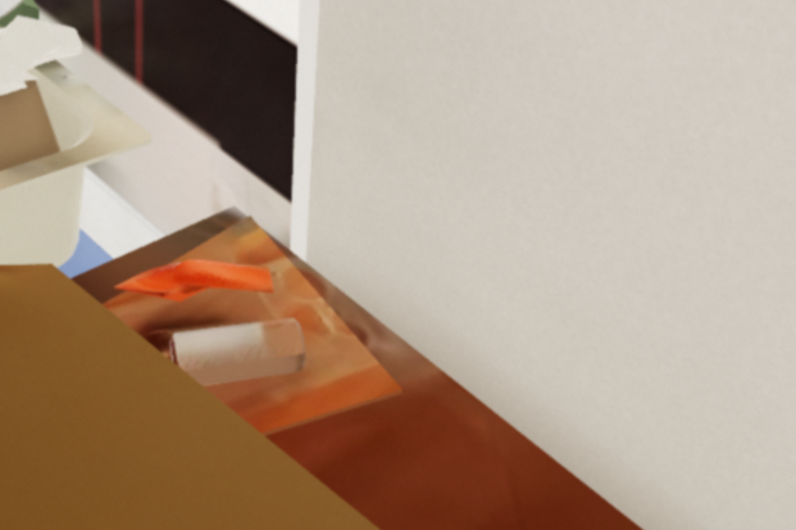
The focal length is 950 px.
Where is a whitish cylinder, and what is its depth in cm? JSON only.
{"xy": [266, 340], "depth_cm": 42.8}
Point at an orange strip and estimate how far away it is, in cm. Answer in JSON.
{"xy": [195, 272], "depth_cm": 46.6}
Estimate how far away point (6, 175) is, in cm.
52.0
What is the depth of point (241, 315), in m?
0.47
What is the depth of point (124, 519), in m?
0.25
